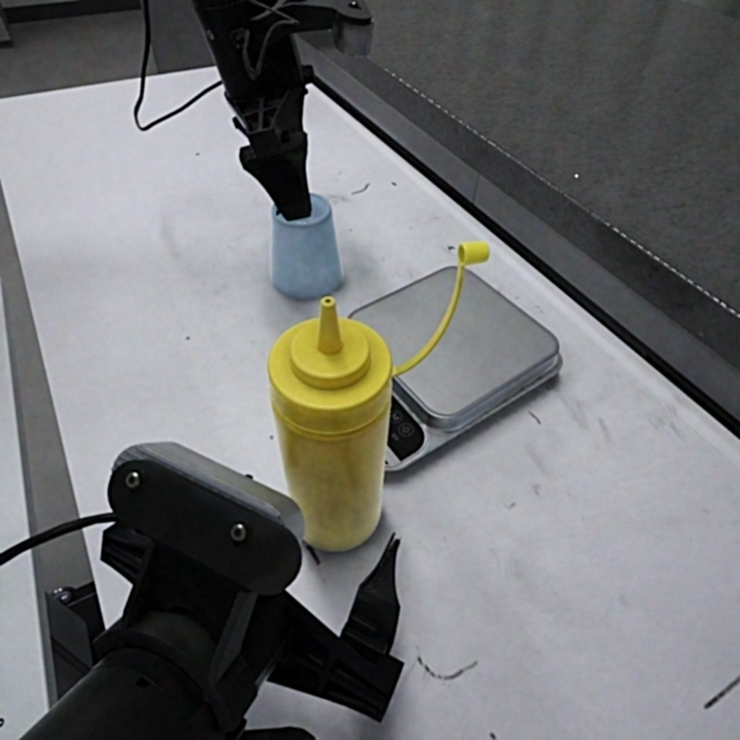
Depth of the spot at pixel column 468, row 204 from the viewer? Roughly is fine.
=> 0.67 m
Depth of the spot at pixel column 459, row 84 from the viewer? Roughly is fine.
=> 0.65 m
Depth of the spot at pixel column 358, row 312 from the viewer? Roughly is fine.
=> 0.46 m
